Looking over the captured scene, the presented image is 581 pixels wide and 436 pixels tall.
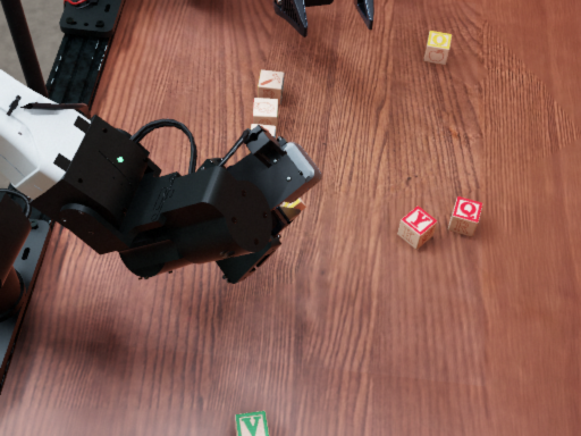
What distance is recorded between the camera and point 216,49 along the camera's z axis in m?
1.182

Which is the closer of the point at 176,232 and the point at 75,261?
the point at 176,232

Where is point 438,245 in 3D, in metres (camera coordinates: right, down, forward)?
(0.169, 0.032, 1.013)

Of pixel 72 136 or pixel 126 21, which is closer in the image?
pixel 72 136

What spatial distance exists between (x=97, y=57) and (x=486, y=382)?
632mm

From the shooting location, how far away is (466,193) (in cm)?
105.9

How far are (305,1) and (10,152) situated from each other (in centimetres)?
49.1

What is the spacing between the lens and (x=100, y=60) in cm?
113.5

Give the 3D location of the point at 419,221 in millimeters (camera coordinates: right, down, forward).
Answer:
(144, 4, 993)

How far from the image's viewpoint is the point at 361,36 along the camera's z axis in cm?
120.8

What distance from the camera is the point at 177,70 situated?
115.6 centimetres

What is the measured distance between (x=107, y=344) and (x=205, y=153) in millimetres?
274

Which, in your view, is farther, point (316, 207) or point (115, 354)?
point (316, 207)

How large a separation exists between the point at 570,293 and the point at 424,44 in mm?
408

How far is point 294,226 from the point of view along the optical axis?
102.0 cm

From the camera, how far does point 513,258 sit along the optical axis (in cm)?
100.8

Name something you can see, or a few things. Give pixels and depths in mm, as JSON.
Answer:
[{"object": "block", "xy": [417, 233], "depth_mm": 985}]

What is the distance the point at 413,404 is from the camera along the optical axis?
899 mm
